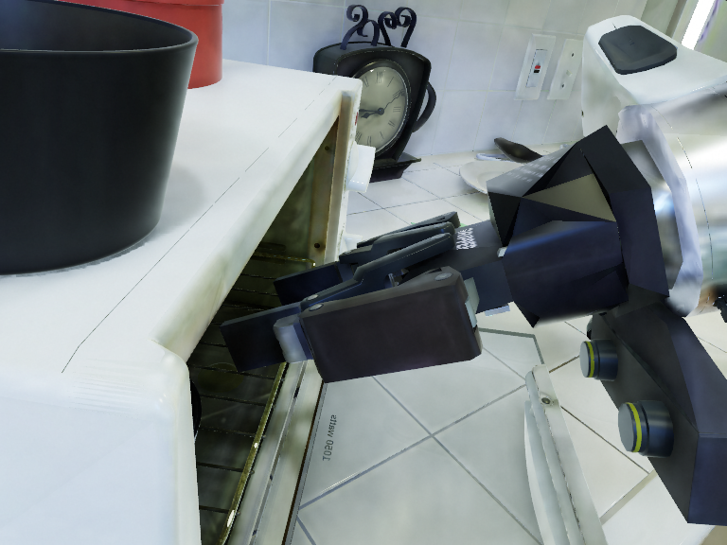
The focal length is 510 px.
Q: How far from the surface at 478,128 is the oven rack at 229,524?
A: It comes to 89.2 cm.
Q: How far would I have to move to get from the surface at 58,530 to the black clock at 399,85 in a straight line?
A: They're about 70.3 cm apart.
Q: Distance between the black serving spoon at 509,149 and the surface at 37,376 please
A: 101.5 cm
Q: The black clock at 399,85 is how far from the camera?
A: The camera is 71.6 cm from the black clock at 399,85.
